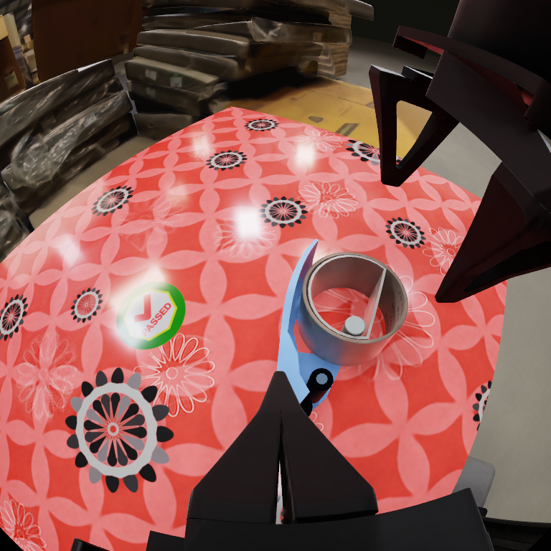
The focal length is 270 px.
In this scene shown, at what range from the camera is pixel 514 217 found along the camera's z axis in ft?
0.16

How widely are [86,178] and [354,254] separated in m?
1.60

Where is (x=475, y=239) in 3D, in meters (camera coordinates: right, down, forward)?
(0.065, -0.012, 0.072)

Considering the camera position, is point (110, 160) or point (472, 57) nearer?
point (472, 57)

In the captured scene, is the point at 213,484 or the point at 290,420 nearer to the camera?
the point at 213,484

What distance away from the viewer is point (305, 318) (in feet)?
0.65

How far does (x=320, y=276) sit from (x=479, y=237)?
15.4 cm

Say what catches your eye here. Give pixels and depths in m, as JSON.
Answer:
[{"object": "grey hollow cylinder", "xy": [389, 300], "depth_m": 0.221}]

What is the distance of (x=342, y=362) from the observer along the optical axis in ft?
0.66

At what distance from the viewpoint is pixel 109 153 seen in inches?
54.32

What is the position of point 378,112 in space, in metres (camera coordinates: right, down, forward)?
(0.060, -0.095, 0.132)

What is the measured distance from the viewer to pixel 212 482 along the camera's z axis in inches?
2.00

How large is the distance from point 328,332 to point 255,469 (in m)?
0.13

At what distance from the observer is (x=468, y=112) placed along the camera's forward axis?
6.1 cm

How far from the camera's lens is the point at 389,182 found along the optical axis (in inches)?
6.56

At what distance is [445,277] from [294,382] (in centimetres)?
9.8

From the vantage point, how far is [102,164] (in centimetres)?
129.5

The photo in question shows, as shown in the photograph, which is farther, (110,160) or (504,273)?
(110,160)
